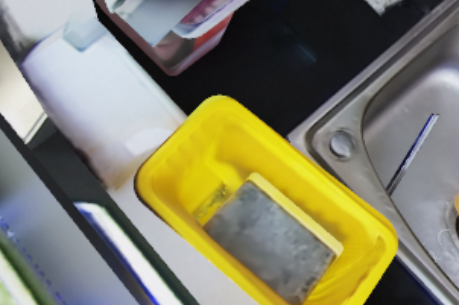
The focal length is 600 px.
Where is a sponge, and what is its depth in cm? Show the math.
Pixel: (301, 260)
Opposite edges: (228, 199), (321, 279)
Size in the image = √((321 − 228)² + (279 − 199)²) = 123 px
True size ≈ 11.0 cm
Depth = focal length × true size / size in the image = 600 × 11.0 / 123 = 53.7 cm
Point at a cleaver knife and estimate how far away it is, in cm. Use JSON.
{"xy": [149, 20], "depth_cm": 62.4}
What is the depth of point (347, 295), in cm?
51.2
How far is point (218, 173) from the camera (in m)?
0.609
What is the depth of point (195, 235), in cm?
52.0
